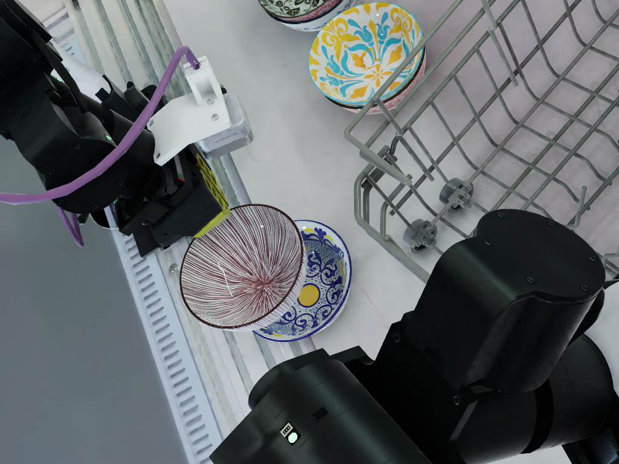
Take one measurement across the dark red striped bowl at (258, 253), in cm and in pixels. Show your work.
Real span ≈ 11.5 cm
Opposite edges: (191, 314), (298, 228)
Apparent span = √((298 − 191)² + (314 − 228)²) = 137 px
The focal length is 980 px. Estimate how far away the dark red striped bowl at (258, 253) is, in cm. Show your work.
Depth = focal length × real span / apparent span = 980 × 11.5 / 137 = 82.3 cm
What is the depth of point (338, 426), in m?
0.40
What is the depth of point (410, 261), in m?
0.78
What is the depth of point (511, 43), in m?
1.00
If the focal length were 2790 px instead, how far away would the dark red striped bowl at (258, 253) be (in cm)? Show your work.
Depth = focal length × real span / apparent span = 2790 × 11.5 / 137 = 234.2 cm
